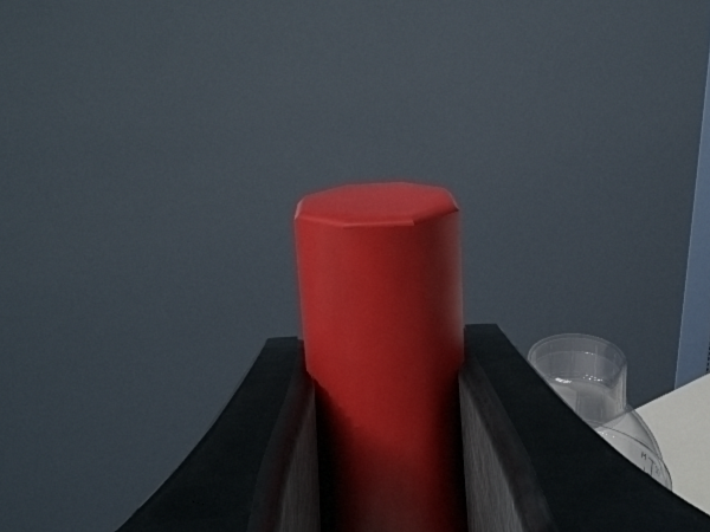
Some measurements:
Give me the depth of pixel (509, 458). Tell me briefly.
It's roughly 9.1 centimetres from the lens.

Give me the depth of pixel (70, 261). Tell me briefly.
It's roughly 90.4 centimetres from the lens.

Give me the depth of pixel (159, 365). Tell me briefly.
It's roughly 98.1 centimetres from the lens.

